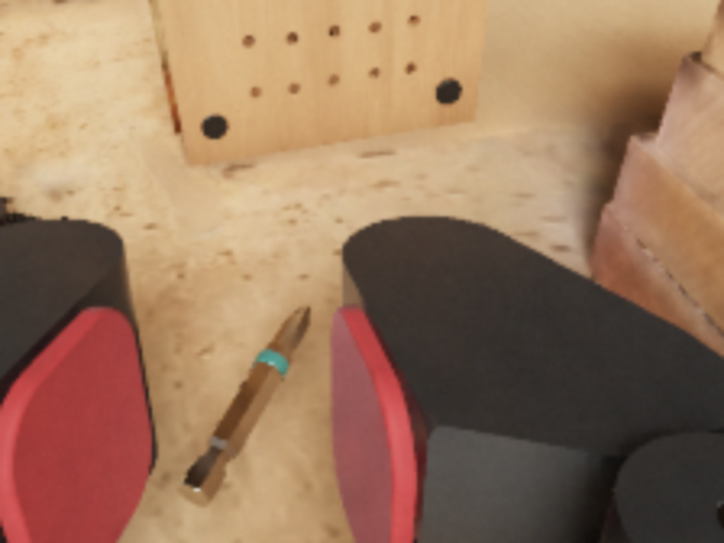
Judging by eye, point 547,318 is 9 cm from the camera.
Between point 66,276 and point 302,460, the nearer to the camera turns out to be point 66,276.
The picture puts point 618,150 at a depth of 21 cm.
